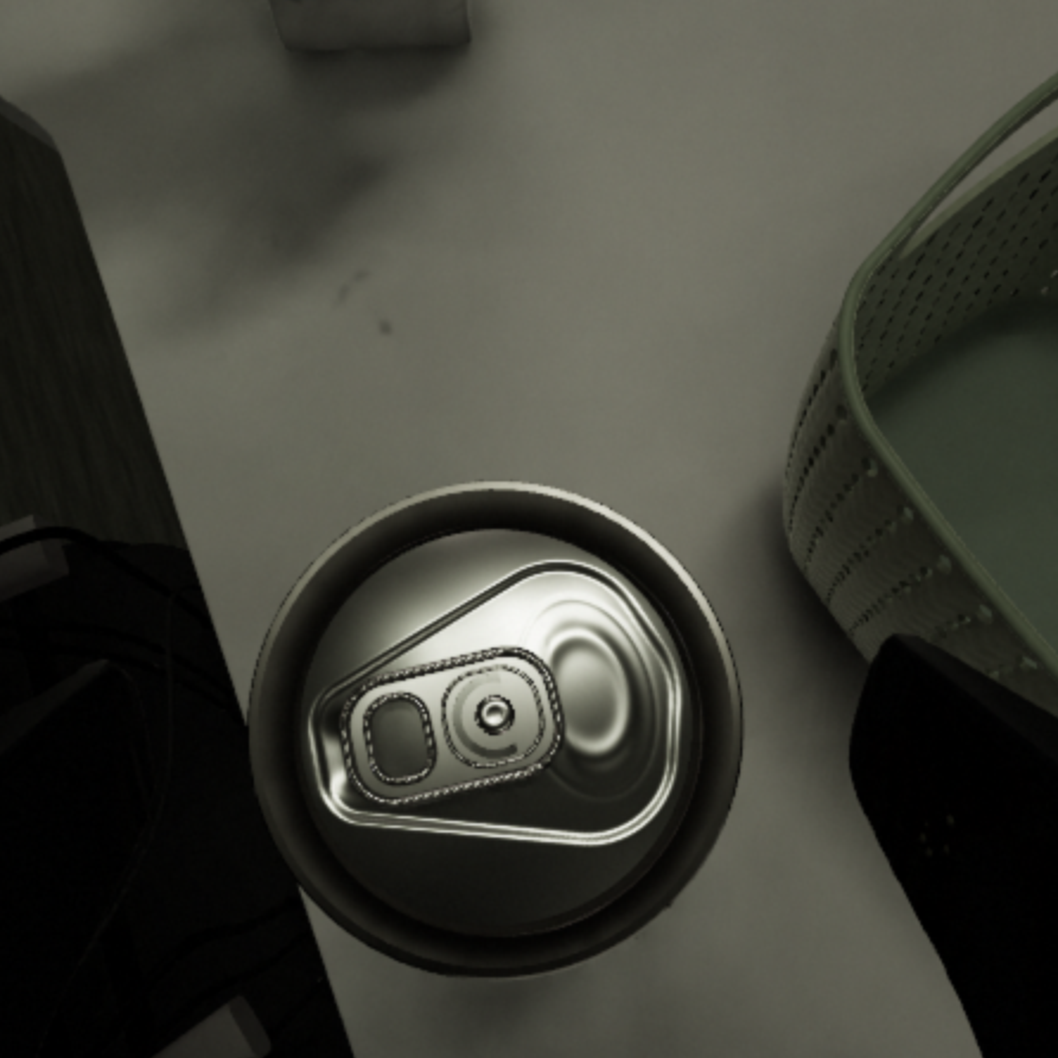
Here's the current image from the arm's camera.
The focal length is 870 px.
[request] For a two-finger grasp, how wide is the soda can at pixel column 470, row 646?
[reply] 0.053 metres
[request] Estimate how far from the lens the soda can at pixel column 470, row 646 is.
[reply] 0.099 metres
